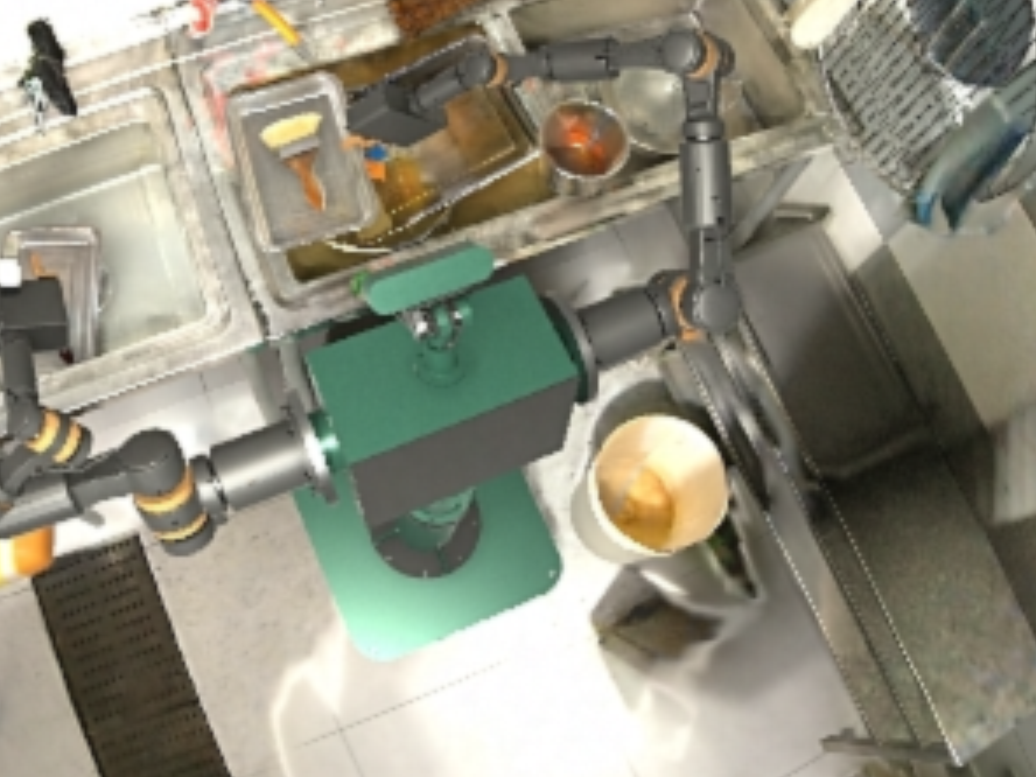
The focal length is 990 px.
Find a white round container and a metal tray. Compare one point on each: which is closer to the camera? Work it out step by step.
White round container: at (677, 488), depth: about 245.0 cm
Metal tray: at (344, 197), depth: about 156.4 cm
Compare the depths: 156.4 < 245.0
Answer: metal tray
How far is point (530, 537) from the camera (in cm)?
216.2
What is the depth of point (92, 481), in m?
1.123
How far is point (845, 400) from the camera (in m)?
1.993
